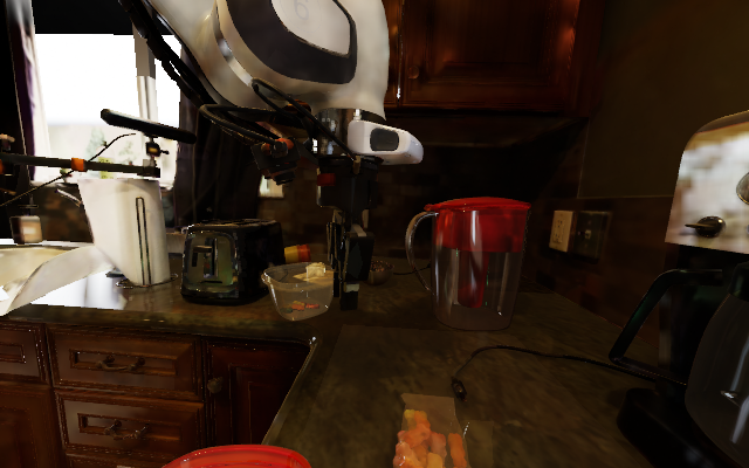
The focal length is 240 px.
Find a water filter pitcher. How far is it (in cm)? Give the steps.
Position in the image: (479, 238)
Edges: (468, 208), (468, 331)
Apparent size = 331 - 208 = 123 px
True size ≈ 24.5 cm
Depth = focal length * true size / apparent size = 240 * 24.5 / 123 = 47.8 cm
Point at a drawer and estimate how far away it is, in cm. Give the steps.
Position in the image: (176, 432)
Edges: (58, 419), (207, 431)
Apparent size = sqrt((207 - 58)^2 + (431 - 419)^2) = 149 px
True size ≈ 36.8 cm
Depth = focal length * true size / apparent size = 240 * 36.8 / 149 = 59.3 cm
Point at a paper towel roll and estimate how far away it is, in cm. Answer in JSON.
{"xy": [97, 199], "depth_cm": 58.4}
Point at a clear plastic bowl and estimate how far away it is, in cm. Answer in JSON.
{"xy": [307, 293], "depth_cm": 47.8}
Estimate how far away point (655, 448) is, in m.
0.239
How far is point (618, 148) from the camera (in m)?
0.556
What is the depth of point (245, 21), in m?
0.175
